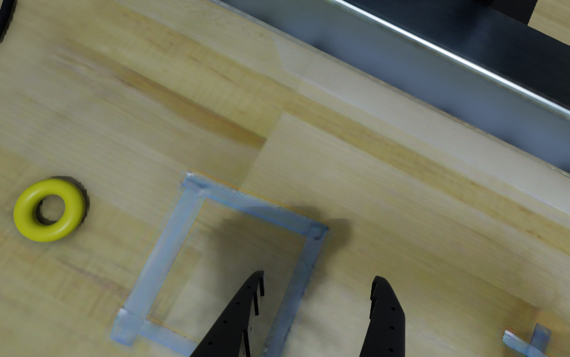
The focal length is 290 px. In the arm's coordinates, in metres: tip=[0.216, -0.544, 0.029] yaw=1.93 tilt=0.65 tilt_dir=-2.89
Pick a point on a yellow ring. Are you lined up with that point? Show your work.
Yellow ring: at (72, 206)
Spot straight below the gripper: (284, 266)
Gap right in the image ≈ -0.133 m
Gap up in the image ≈ 0.037 m
Image right, in the arm's axes = (cos(yaw), sin(yaw)) = (cos(1.93), sin(1.93)) = (-0.352, 0.936)
Image up, in the arm's axes = (-sin(yaw), cos(yaw)) = (-0.936, -0.352)
Move = gap right × image right + gap up × image up = -0.133 × (-0.352, 0.936) + 0.037 × (-0.936, -0.352) = (0.012, -0.138) m
Target = tip + move = (0.216, -0.544) + (0.012, -0.138) = (0.228, -0.682) m
Length of the move = √(0.012² + (-0.138)²) = 0.139 m
Lined up (within 0.02 m)? 0.139 ≥ 0.02, so no
